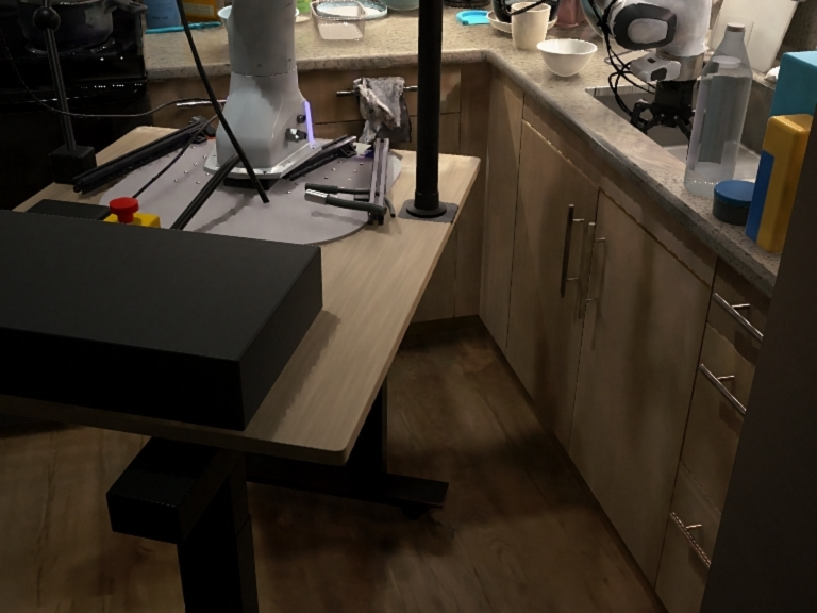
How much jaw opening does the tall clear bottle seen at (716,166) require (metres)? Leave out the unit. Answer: 0.07
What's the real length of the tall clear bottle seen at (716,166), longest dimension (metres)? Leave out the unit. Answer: 0.26
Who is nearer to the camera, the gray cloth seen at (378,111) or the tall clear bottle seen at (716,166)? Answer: tall clear bottle
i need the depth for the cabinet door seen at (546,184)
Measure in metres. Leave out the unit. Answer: 2.06
